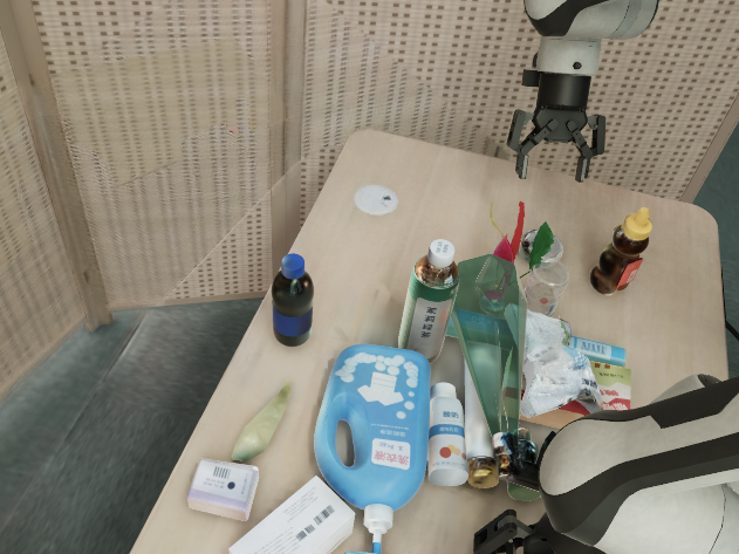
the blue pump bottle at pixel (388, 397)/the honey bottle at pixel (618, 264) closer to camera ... blue pump bottle
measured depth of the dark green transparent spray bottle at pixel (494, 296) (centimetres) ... 91.4
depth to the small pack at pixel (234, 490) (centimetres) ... 83.1
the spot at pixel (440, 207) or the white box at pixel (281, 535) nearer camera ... white box at pixel (281, 535)
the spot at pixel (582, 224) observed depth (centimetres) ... 123.5
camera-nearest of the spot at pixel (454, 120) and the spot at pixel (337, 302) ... spot at pixel (337, 302)
